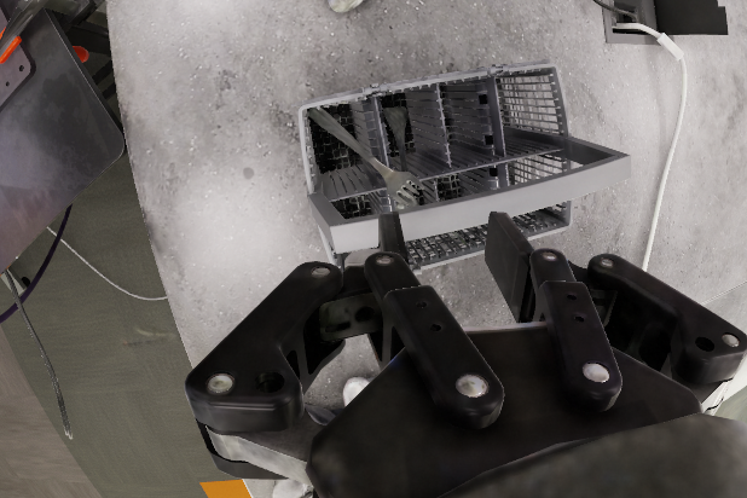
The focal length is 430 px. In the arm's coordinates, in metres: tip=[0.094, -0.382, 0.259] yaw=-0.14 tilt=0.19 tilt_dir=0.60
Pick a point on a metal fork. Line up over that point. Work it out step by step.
Metal fork: at (393, 114)
Spot straight below the gripper: (372, 165)
Error right in the image: about 0.033 m
Error up in the image: about 0.037 m
Image right, in the arm's axes = (cos(yaw), sin(yaw)) = (cos(-0.14), sin(-0.14)) = (0.990, -0.140)
Image up, in the arm's axes = (-sin(yaw), cos(yaw)) = (0.140, 0.990)
Move = error right * image right + error up * image up = 0.033 * (0.990, -0.140) + 0.037 * (0.140, 0.990) = (0.038, 0.032) m
Goal = tip + move = (0.094, -0.382) + (0.038, 0.032) = (0.132, -0.350) m
Length of the move = sqrt(0.038^2 + 0.032^2) = 0.050 m
Lined up before moving (within 0.02 m)? 0.050 >= 0.02, so no
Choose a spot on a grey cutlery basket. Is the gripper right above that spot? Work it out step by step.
Grey cutlery basket: at (475, 127)
Spot straight below the gripper: (372, 165)
Error right in the image: about 0.100 m
Error up in the image: about 0.027 m
Image right, in the arm's axes = (cos(yaw), sin(yaw)) = (cos(-0.14), sin(-0.14)) = (0.990, -0.140)
Image up, in the arm's axes = (-sin(yaw), cos(yaw)) = (0.140, 0.990)
Move = error right * image right + error up * image up = 0.100 * (0.990, -0.140) + 0.027 * (0.140, 0.990) = (0.103, 0.013) m
Goal = tip + move = (0.094, -0.382) + (0.103, 0.013) = (0.197, -0.369) m
Length of the move = sqrt(0.103^2 + 0.013^2) = 0.104 m
Lined up (within 0.02 m)? 0.104 >= 0.02, so no
